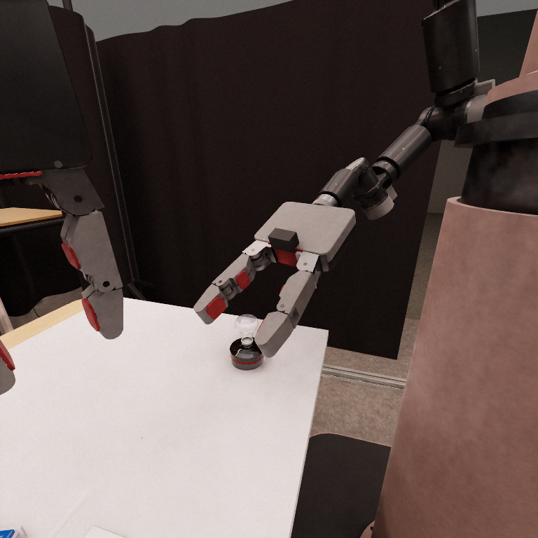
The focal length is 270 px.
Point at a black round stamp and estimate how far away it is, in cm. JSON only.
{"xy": [246, 326], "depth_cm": 37.7}
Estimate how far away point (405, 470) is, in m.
0.303
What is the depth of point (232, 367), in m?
0.399
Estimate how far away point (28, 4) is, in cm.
17.4
